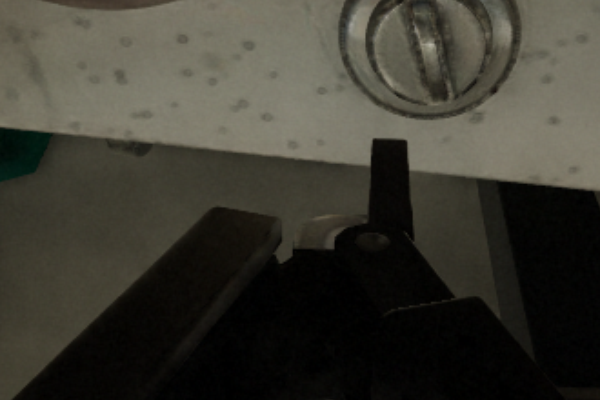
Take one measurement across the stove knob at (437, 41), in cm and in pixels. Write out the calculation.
Physical size ≈ 3.6 cm
Edges: (365, 41), (492, 41)
Size in pixels = 492 - 365 = 127 px
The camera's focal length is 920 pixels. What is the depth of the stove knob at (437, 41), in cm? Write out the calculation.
Distance = focal length * physical size / size in pixels = 920 * 3.6 / 127 = 26.1 cm
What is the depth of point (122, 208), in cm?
95.9
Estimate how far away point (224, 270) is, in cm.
10.9
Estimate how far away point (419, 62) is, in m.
0.258
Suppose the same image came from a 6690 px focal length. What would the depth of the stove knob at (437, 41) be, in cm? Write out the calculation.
Distance = focal length * physical size / size in pixels = 6690 * 3.6 / 127 = 189.6 cm
